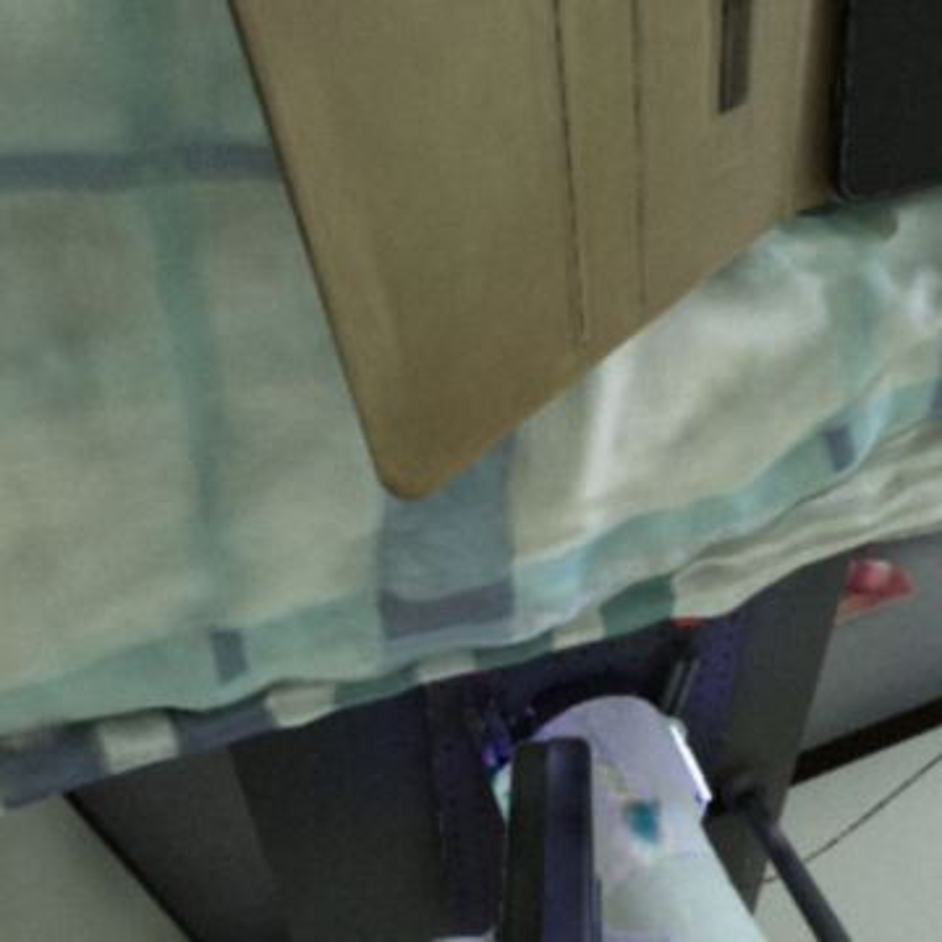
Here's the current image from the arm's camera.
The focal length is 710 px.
[request] What distance along the pointing axis separates the jaws from pixel <45, 208> in centimeters?
[reply] about 14.3 centimeters
[request] Which direction and how far sideways to align the fingertips with pixel <45, 208> in centimeters?
[reply] 14.8 centimeters left
[request] My fingers vs pixel <527, 590>: how far apart, left to right in centimeters?
[reply] 1.5 centimeters left
